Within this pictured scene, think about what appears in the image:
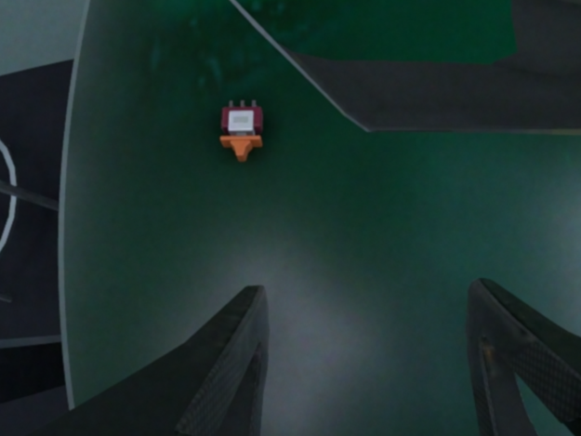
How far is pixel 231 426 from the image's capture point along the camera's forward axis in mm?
89

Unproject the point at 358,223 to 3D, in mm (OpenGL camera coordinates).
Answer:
(25, -2, -164)

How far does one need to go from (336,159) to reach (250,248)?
0.047 metres

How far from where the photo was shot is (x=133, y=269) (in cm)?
16.3

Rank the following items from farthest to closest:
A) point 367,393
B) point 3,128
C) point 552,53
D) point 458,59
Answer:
point 3,128
point 458,59
point 367,393
point 552,53

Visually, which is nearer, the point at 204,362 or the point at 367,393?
the point at 204,362

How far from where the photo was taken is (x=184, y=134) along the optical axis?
6.79 inches

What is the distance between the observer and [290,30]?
18.0 centimetres

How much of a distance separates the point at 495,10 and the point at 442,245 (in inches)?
4.73

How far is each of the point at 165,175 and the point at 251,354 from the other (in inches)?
3.99

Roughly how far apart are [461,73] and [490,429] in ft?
0.304

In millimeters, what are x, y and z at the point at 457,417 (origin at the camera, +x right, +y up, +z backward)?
(61, -78, -149)

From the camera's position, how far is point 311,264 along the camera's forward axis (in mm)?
162

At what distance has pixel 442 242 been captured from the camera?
0.162m

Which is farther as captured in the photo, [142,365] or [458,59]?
[458,59]

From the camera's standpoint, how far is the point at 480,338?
0.309 feet

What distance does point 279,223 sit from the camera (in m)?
0.165

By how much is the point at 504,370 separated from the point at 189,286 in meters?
0.112

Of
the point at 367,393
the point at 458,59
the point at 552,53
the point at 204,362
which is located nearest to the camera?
the point at 552,53

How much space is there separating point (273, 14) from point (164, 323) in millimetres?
137

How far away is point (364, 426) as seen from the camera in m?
0.150

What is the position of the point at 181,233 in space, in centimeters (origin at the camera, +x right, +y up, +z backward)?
(-4.1, -0.6, -16.5)

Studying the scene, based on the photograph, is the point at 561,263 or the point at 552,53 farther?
the point at 561,263
